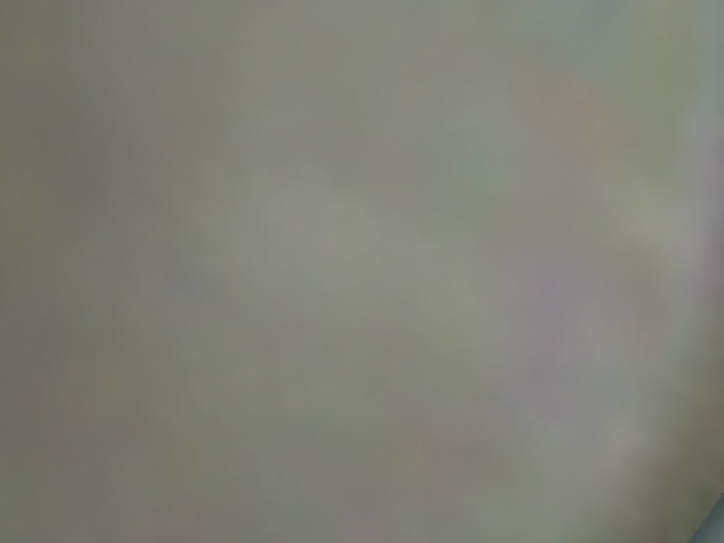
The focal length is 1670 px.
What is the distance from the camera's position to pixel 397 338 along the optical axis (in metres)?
0.07

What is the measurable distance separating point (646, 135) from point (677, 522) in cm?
1.8

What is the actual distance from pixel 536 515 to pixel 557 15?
0.073 feet

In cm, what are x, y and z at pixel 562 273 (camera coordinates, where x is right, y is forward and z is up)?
(0.9, 7.1, 0.0)

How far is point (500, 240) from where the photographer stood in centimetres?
7.1

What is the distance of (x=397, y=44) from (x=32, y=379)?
0.02 meters

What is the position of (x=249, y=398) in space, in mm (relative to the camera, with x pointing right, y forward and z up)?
(-5, 74, -6)

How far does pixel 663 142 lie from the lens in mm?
69

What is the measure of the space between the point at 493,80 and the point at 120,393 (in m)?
0.02

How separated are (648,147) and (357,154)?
12mm

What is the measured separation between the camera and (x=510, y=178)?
0.07 meters

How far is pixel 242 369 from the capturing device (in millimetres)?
73

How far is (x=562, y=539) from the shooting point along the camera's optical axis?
7.4 cm

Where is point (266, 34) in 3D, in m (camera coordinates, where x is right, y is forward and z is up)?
(-0.004, 0.069, 0.010)

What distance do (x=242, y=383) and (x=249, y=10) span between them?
0.64 inches

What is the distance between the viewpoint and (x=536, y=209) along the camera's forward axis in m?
0.07

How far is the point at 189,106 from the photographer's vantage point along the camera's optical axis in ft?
0.23

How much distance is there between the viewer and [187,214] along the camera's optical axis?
7.2cm
